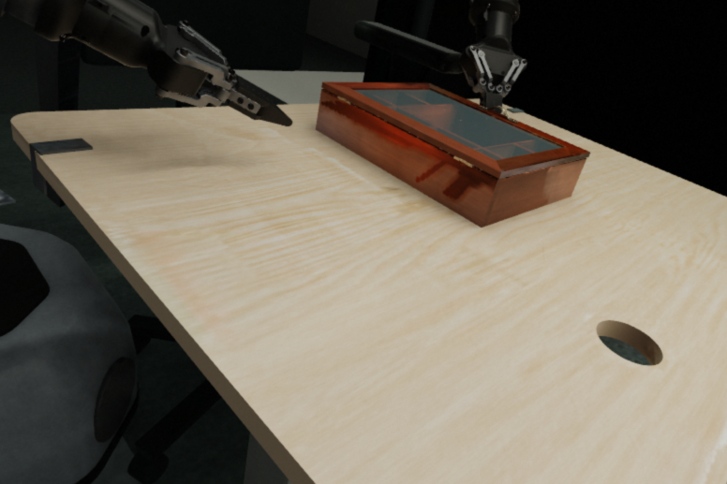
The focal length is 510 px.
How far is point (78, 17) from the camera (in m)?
0.361
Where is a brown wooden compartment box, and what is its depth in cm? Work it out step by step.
Location: (364, 117)
Edge pixels: (327, 82), (557, 201)
Span in pixels = sqrt((557 - 327)^2 + (201 - 82)^2) = 259 px
True span: about 29.7 cm
Depth = focal length * true span / span in pixels = 510 * 29.7 / 259 = 58.5 cm
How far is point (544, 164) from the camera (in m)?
0.520
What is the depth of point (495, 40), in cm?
69.8
